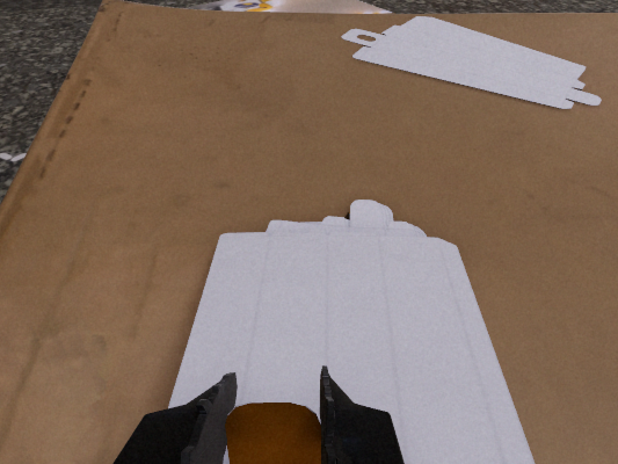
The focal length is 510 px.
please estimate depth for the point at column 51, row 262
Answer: Around 30.0 cm.
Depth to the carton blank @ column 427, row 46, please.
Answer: Around 53.0 cm.
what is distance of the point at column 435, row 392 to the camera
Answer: Around 15.3 cm.
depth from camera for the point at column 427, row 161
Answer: Around 39.1 cm.
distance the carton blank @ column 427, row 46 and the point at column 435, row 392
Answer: Around 45.7 cm.
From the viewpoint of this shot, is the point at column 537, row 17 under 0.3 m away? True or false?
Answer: False.
